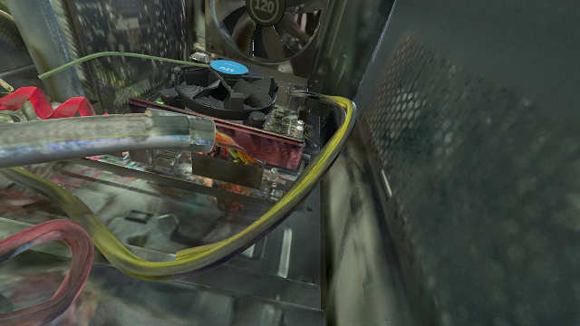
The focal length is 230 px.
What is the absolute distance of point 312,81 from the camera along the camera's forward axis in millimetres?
291

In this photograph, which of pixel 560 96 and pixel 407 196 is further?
pixel 407 196

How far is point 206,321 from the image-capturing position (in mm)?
103

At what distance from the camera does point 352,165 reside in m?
0.200

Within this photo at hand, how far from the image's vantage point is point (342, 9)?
0.796 feet

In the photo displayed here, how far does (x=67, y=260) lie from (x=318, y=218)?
5.73 inches

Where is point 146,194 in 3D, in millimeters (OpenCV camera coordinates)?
(-100, 22, 159)

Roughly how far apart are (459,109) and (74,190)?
23.2 cm

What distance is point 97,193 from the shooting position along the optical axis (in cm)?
15.1

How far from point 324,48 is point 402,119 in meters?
0.150

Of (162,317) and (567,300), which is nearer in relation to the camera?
(567,300)

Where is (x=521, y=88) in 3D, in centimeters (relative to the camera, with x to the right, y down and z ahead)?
(8.5, -2.7, 8.4)

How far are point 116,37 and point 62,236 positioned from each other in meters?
0.156

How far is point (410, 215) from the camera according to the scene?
0.130 meters

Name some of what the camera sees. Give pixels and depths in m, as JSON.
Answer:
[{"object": "cooler fan", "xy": [225, 76], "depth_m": 0.195}]

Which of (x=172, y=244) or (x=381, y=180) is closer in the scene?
(x=172, y=244)

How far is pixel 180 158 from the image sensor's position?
0.584 feet

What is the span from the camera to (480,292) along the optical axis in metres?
0.081
